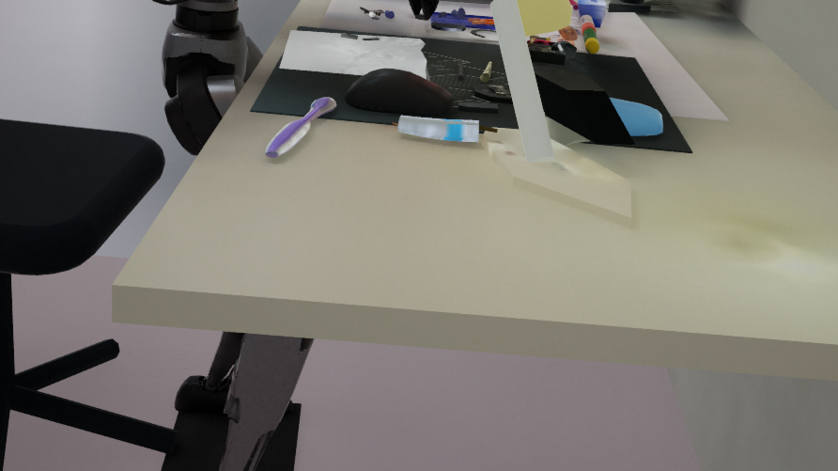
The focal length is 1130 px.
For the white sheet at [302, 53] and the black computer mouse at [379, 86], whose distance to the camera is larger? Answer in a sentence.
The white sheet sits farther back.
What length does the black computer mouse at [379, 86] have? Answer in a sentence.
I'd put the black computer mouse at [379, 86] at 0.11 m.
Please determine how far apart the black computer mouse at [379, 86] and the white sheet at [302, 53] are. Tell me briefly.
Estimated: 0.25 m.
